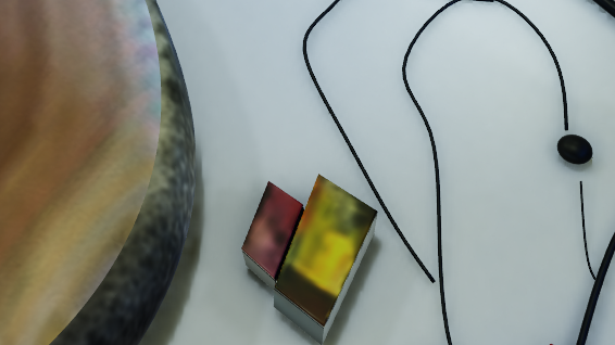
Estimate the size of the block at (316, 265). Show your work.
Actual size ≈ 5.9 cm
Opposite edges: (292, 320), (350, 194)
Size in pixels = √((350 - 292)² + (320 - 194)²) = 139 px
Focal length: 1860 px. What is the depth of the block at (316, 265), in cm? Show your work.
Distance from the camera = focal length × actual size / size in pixels = 1860 × 5.9 / 139 = 78.9 cm
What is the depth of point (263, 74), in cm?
84.9
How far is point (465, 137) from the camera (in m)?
0.842
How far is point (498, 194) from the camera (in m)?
0.830
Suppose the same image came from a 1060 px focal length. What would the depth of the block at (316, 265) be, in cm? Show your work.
Distance from the camera = focal length × actual size / size in pixels = 1060 × 5.9 / 139 = 45.0 cm
